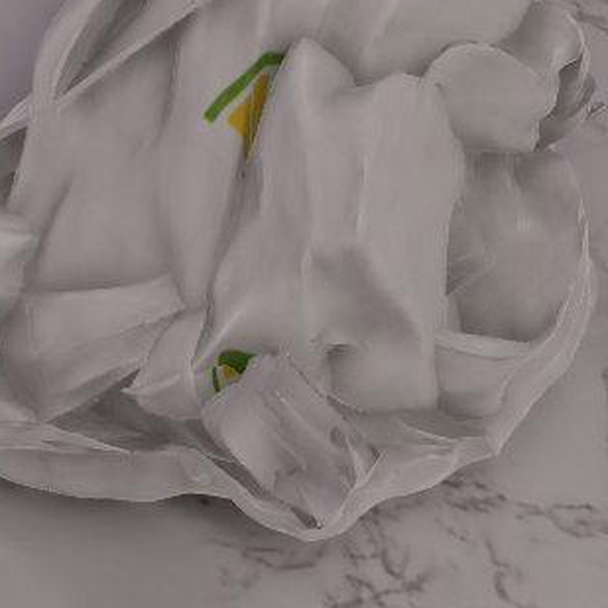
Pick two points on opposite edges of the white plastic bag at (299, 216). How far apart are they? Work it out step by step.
True size ≈ 17.5 cm
Edges: (45, 33), (542, 392)
Apparent size = √((542 − 45)² + (392 − 33)²) = 613 px
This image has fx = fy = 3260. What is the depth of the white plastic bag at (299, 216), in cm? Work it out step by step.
Distance from the camera = focal length × true size / apparent size = 3260 × 17.5 / 613 = 93.1 cm
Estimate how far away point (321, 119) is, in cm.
87.9
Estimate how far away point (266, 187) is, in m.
0.880
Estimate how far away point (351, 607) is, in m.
0.950
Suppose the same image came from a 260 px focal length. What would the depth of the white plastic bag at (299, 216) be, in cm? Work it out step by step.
Distance from the camera = focal length × true size / apparent size = 260 × 17.5 / 613 = 7.4 cm
